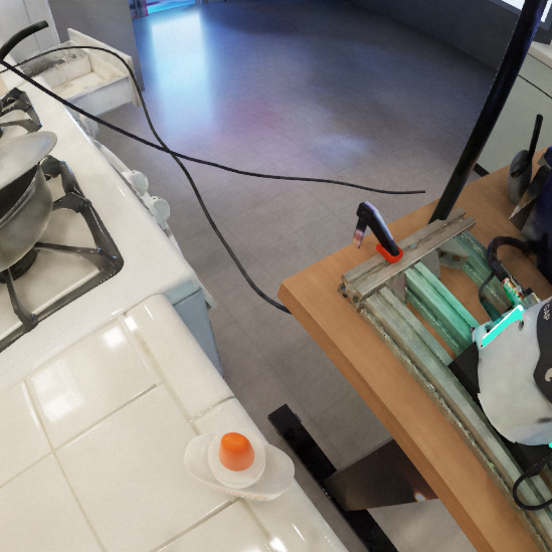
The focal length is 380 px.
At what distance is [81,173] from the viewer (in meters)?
0.450

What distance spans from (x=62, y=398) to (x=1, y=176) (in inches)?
9.03

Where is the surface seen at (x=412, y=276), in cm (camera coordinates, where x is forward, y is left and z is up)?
(47.6, -17.9, 0.5)

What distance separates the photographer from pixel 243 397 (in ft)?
3.915

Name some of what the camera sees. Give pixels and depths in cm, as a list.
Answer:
- white glue bottle (272, 469): 15.9 cm
- silver pot (17, 228): 30.2 cm
- burner grate (75, 199): 39.8 cm

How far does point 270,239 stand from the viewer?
5.302 ft

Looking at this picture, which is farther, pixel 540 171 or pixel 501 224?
pixel 501 224

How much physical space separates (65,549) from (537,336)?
0.447m

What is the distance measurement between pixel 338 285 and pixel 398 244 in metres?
0.103

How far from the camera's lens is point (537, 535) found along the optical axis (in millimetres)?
297

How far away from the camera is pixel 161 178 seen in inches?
72.79

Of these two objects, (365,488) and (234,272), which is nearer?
(365,488)

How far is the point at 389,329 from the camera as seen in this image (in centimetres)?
43.0

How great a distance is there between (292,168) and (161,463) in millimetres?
1835

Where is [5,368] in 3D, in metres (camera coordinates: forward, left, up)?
(0.288, 0.260, -0.076)

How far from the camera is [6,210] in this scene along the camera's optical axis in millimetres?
379

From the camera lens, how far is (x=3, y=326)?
0.332 metres

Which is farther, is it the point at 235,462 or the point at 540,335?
the point at 540,335
